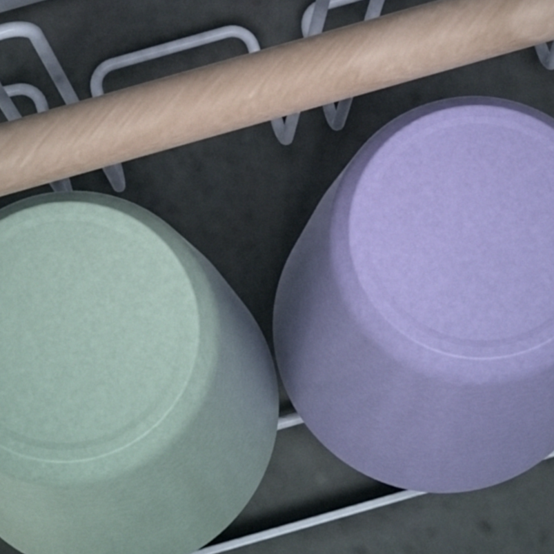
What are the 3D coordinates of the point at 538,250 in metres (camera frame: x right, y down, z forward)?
(0.052, -0.005, 0.378)

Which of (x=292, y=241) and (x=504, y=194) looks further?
(x=292, y=241)

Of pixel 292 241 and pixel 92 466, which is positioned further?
pixel 292 241

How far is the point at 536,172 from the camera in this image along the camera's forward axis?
38.1cm

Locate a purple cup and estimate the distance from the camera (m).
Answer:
[452,383], 0.379 m

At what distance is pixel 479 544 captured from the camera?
512 mm

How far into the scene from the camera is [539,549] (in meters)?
0.51

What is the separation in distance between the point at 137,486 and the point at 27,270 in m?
0.05

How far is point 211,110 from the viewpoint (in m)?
0.36

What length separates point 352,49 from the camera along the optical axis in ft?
1.18

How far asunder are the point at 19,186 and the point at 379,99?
0.19 meters

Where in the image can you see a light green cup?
(47, 339)

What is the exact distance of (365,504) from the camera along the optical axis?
501 mm

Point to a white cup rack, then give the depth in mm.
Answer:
[315,56], 361 mm

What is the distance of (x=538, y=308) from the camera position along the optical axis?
375mm

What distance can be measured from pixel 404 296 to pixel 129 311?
55 mm

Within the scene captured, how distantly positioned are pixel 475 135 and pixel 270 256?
0.489 ft

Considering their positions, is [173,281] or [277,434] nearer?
[173,281]

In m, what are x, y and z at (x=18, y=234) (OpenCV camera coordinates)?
(-0.052, -0.008, 0.378)

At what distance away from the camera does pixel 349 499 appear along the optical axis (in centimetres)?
51.4
